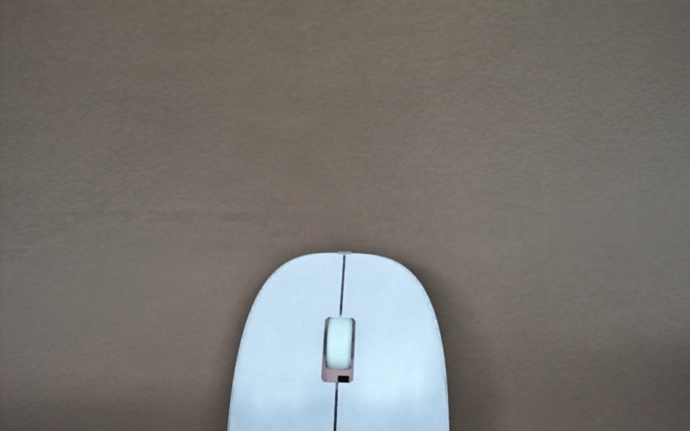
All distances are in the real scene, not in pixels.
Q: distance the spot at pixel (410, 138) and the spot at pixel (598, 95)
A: ~2.6 in
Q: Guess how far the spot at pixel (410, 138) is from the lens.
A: ~7.1 in
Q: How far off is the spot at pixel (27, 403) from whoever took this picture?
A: ~6.7 in
